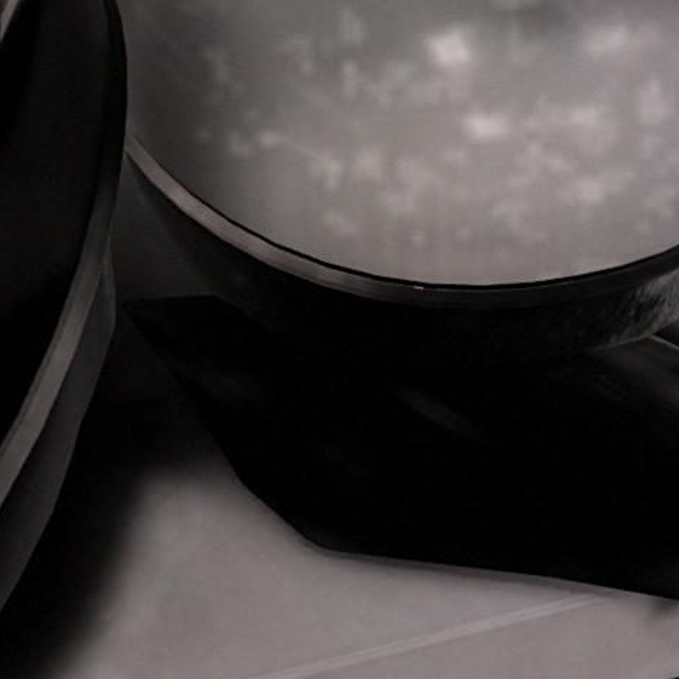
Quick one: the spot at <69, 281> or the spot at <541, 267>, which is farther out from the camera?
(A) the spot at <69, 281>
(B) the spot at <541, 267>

(B)

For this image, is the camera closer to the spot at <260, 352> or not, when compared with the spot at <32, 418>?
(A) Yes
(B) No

(B)

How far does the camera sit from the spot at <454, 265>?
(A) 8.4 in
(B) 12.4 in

(B)

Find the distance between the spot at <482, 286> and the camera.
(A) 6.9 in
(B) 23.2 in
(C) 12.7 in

(C)

